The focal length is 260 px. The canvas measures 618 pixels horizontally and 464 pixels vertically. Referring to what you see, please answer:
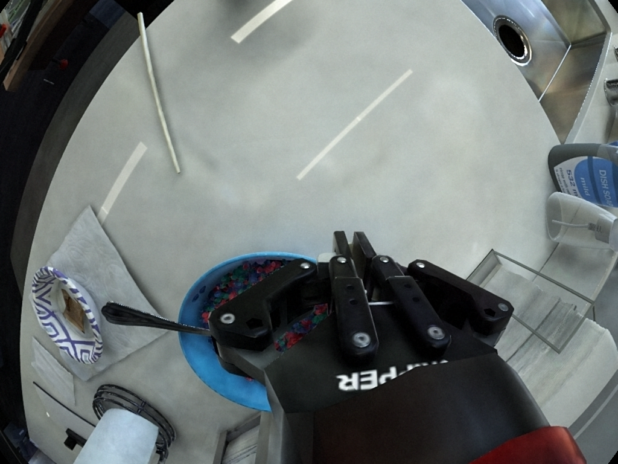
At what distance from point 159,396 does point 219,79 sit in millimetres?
433

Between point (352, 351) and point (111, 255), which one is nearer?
point (352, 351)

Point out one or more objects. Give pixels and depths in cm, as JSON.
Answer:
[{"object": "whitish rectangular slab", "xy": [545, 406], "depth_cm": 10.2}, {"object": "patterned paper bowl", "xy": [76, 346], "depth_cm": 25.2}, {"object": "clear pump bottle", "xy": [586, 221], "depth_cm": 18.3}, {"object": "clear holder", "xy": [533, 307], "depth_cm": 16.8}, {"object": "brown small packet", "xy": [76, 315], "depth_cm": 25.1}, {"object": "white board", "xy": [89, 429], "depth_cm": 33.1}]

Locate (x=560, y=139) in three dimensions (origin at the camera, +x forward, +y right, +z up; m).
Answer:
(0.266, 0.414, 0.152)

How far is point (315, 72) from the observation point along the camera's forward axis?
0.215m

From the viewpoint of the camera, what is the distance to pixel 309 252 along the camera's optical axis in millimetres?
254

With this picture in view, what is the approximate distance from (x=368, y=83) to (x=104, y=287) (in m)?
0.382

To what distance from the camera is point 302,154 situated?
233 millimetres

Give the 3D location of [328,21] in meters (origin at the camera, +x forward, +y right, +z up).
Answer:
(0.202, 0.020, 0.211)

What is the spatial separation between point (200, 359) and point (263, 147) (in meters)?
0.212

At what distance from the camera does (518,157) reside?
0.238 meters

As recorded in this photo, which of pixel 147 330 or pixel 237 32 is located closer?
pixel 237 32

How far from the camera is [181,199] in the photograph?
0.777 ft

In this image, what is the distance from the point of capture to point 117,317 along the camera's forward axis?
0.164 meters

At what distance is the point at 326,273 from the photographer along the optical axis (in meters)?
0.126

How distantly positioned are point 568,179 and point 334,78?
0.318 metres

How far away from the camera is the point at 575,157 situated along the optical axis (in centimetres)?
18.6

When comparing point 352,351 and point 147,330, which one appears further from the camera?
point 147,330
